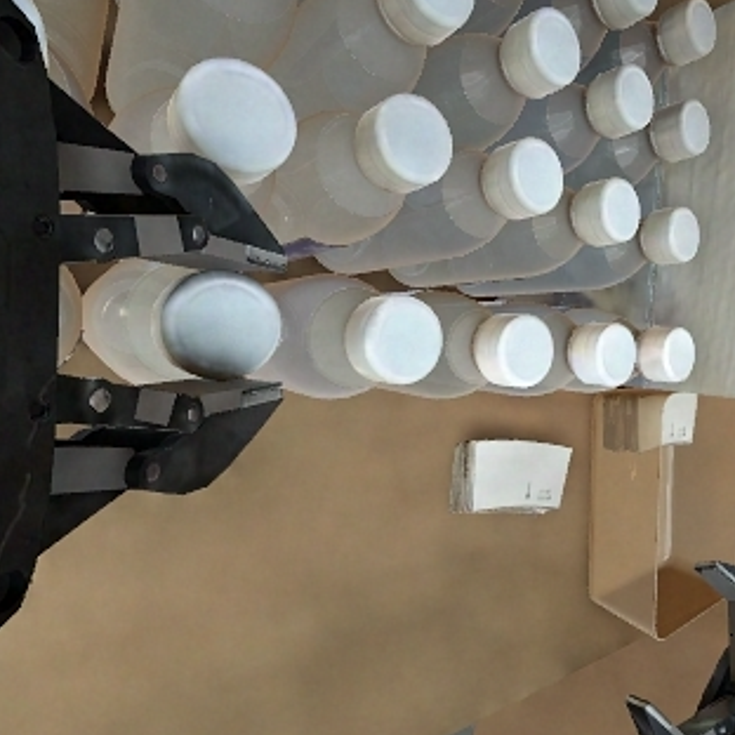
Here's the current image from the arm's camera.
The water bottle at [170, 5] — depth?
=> 20.0 centimetres
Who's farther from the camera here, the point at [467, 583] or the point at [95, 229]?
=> the point at [467, 583]
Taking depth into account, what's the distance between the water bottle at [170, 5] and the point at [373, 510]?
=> 33.3 centimetres
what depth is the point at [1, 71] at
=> 7.6 centimetres
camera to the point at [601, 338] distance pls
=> 22.8 centimetres
